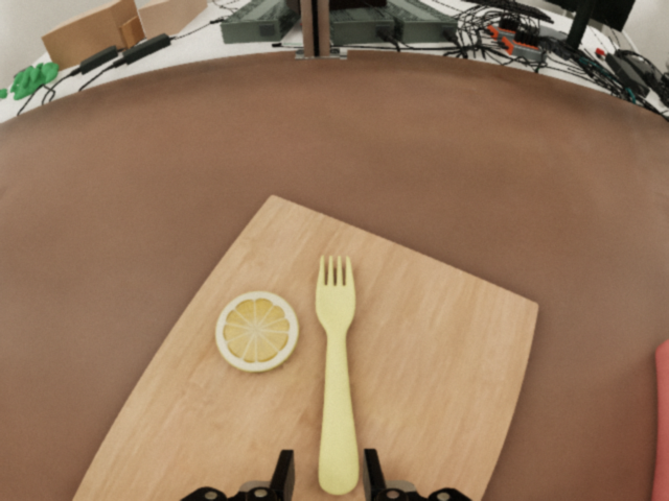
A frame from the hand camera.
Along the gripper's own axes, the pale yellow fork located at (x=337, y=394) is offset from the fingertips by 0 centimetres right, 3 centimetres up and 4 centimetres forward.
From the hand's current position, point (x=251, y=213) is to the left.
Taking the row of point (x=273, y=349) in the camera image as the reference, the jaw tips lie below it.
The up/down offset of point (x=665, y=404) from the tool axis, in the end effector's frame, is 3 centimetres down.
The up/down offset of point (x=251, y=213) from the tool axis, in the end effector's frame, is 15 centimetres up.
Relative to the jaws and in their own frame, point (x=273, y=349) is 4 centimetres left, 5 centimetres up and 5 centimetres forward.
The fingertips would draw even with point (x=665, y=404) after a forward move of 2 centimetres.
